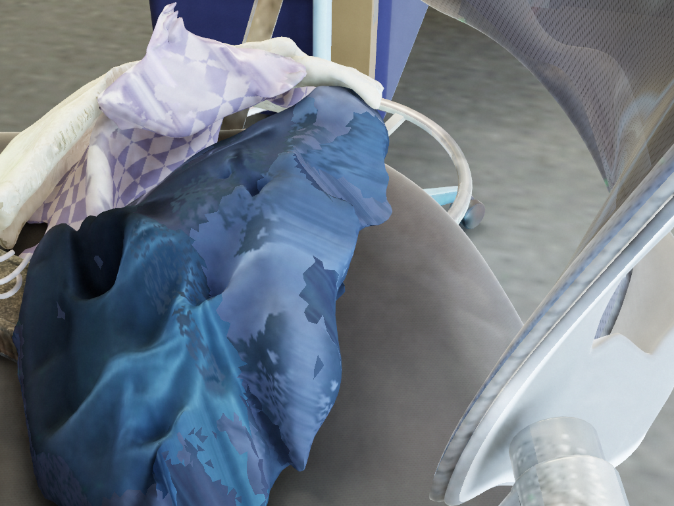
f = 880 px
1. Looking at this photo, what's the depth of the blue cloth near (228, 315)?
Around 43.4 cm.
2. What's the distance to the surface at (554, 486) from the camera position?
Approximately 18.7 cm.
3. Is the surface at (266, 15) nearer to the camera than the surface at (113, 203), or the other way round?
It's the surface at (113, 203).
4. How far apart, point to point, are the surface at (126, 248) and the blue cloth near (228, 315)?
Around 6.7 cm, point to point.
